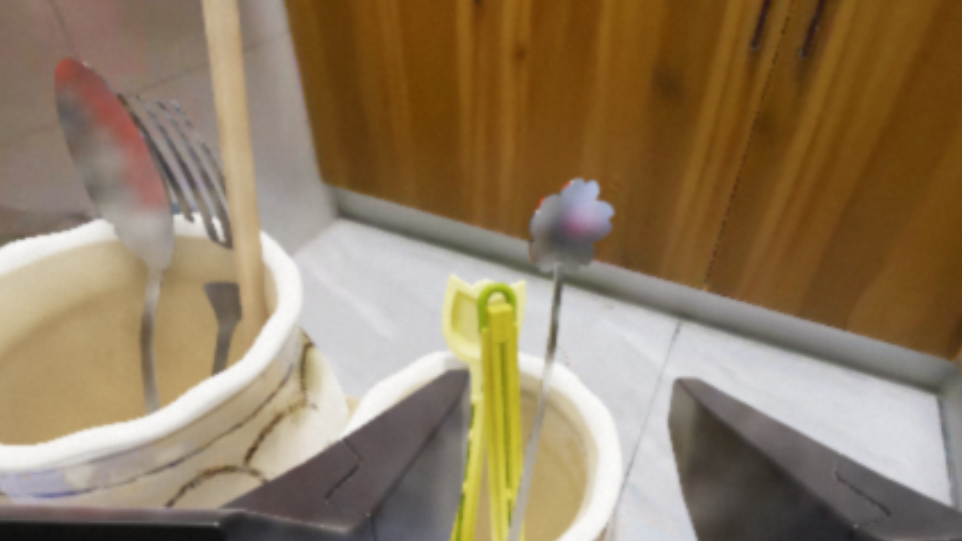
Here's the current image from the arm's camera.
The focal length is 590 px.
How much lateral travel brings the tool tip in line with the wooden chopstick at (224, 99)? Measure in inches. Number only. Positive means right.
-3.1
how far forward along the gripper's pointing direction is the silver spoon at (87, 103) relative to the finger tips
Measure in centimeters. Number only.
6.2
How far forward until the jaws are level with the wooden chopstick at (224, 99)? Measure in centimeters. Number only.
5.3
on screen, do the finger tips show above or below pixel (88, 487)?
above
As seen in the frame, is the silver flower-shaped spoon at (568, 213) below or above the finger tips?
above
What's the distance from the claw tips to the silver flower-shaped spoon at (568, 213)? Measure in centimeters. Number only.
7.4
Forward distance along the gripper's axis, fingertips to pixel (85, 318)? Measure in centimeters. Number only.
6.6
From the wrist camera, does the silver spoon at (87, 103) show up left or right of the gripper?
left
